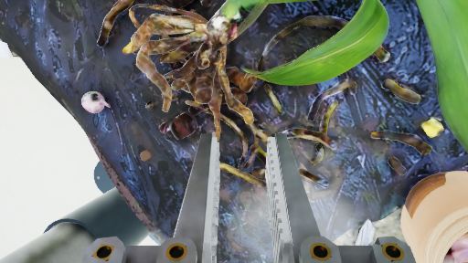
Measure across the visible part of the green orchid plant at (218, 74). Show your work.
True span: about 10.1 cm
Opposite edges: (218, 10), (218, 140)
Apparent span = 140 - 10 = 130 px
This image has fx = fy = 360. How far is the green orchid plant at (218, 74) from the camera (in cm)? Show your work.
Depth = focal length * true span / apparent span = 360 * 10.1 / 130 = 28.0 cm
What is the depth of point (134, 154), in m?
0.357
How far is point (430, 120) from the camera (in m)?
0.283
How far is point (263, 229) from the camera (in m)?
0.337
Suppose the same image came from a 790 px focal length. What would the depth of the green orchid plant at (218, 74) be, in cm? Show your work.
Depth = focal length * true span / apparent span = 790 * 10.1 / 130 = 61.4 cm
